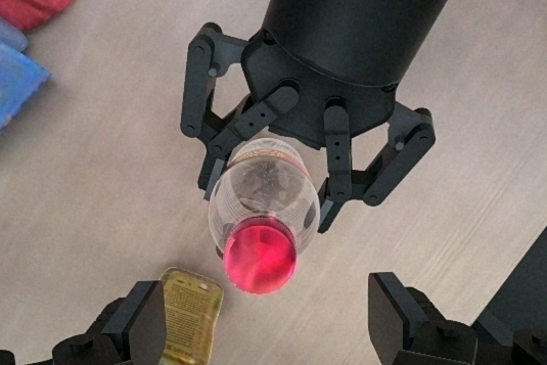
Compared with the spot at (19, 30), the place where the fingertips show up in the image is lower.
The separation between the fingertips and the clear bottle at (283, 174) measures 4.3 inches.
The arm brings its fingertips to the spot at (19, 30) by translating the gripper 8.0 inches to the left, 4.7 inches up and 11.4 inches forward.
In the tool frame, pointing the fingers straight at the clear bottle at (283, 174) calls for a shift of 0.4 inches to the right and 1.0 inches up.
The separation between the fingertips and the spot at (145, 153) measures 12.1 inches.
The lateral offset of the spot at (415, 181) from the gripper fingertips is 5.3 inches to the right.
